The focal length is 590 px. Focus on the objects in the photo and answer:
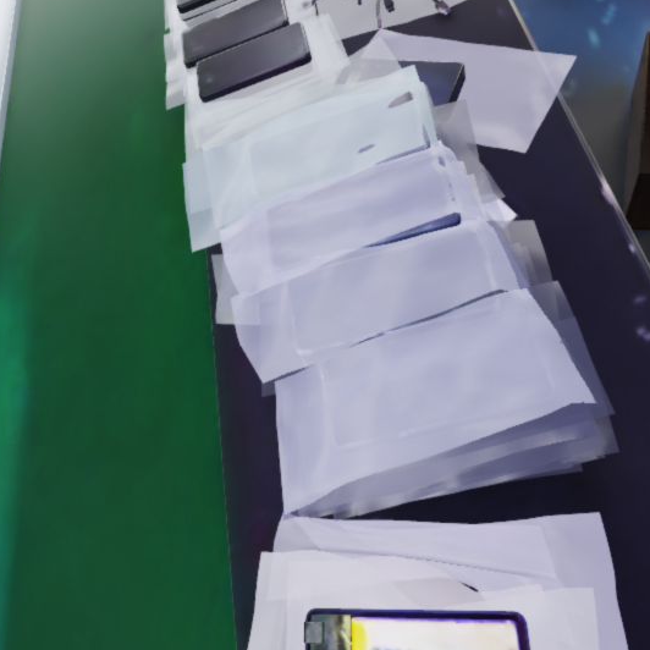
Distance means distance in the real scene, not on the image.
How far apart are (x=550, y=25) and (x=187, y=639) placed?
68.06 inches

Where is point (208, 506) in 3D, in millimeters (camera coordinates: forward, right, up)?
(522, -106, -165)

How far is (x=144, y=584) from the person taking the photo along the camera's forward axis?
0.505 meters

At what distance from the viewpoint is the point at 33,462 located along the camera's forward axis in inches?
23.32

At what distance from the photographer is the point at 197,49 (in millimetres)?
736

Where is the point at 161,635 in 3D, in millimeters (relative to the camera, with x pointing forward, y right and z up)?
(481, -138, -263)

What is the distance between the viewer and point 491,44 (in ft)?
2.194

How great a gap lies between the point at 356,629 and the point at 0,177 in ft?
2.527

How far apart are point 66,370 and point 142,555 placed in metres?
0.230

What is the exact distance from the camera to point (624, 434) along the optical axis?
45.4cm

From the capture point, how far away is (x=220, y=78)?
69.9 cm

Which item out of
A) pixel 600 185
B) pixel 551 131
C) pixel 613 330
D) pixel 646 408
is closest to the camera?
pixel 646 408

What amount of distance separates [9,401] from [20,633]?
0.243 metres

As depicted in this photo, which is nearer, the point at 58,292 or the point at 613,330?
the point at 613,330

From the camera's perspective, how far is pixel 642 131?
47.13 inches

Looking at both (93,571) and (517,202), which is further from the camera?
(517,202)

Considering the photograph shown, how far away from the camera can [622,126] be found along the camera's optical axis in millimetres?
1432
